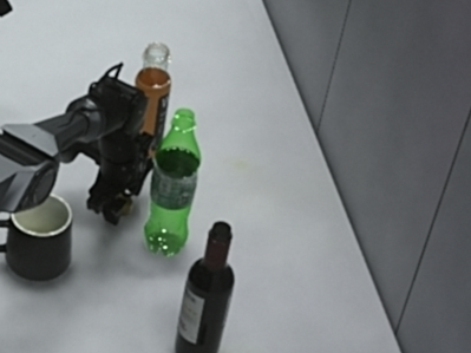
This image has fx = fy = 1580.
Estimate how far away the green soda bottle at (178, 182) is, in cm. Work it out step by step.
Actual span ≈ 6.3 cm
Edges: (151, 178), (197, 186)
Apparent span = √((197 - 151)² + (186 - 178)²) = 47 px
Depth = focal length · actual span / apparent span = 1580 · 6.3 / 47 = 211.8 cm
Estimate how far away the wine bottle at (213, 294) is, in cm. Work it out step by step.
Actual span ≈ 6.1 cm
Edges: (184, 288), (231, 299)
Apparent span = √((231 - 184)² + (299 - 288)²) = 48 px
Depth = focal length · actual span / apparent span = 1580 · 6.1 / 48 = 200.8 cm
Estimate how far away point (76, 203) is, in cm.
228.3
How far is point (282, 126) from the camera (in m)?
2.417
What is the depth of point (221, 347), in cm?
212.1
